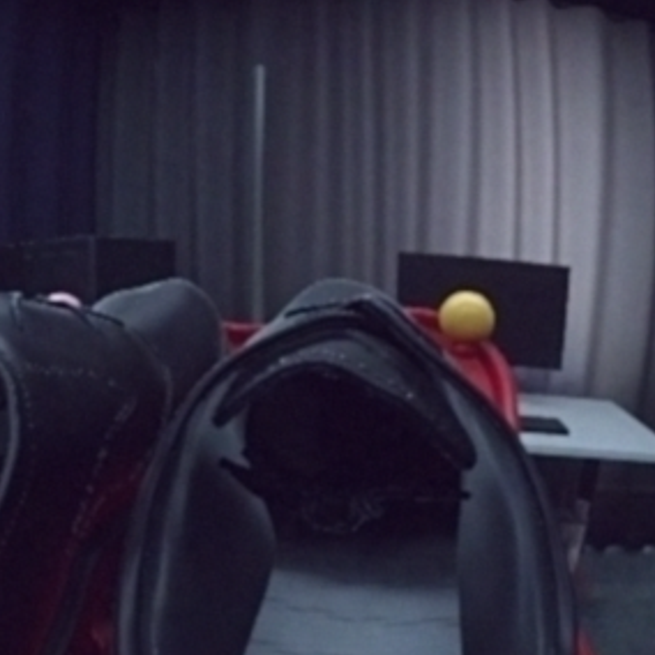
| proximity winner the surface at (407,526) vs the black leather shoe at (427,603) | the black leather shoe at (427,603) |
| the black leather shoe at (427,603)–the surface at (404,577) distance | 0.5 inches |
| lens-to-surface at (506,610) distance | 4.2 inches |
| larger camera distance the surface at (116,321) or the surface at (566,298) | the surface at (566,298) |
